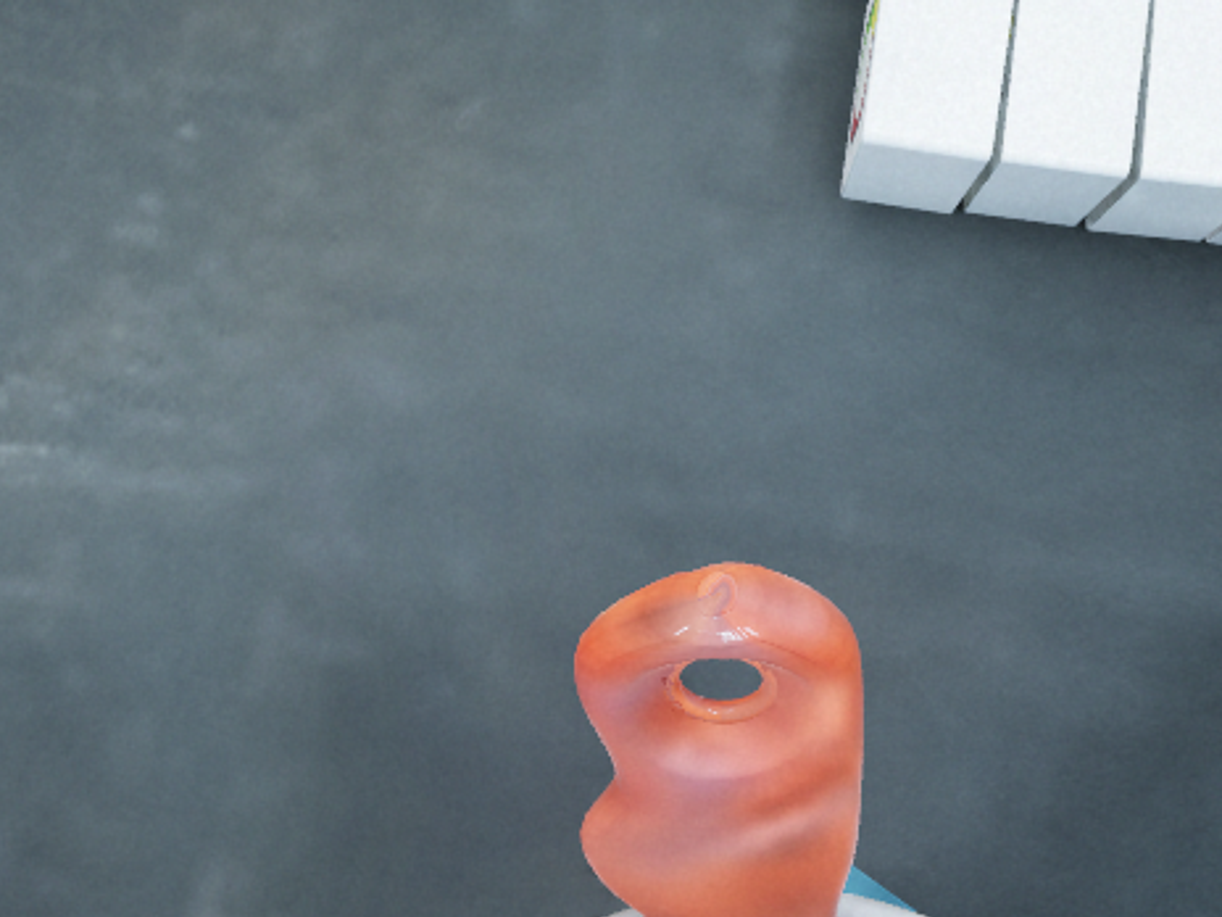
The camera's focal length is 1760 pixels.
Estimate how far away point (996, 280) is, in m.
0.324
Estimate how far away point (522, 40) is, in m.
0.326
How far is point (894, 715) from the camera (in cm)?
31.8
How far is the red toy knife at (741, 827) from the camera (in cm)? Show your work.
Real size ≈ 2.7 cm
Endpoints: (595, 803), (855, 846)
Size in pixels = √((855 - 595)² + (846 - 803)²) = 264 px
Distance from the camera = focal length × real size / size in pixels = 1760 × 2.7 / 264 = 18.0 cm
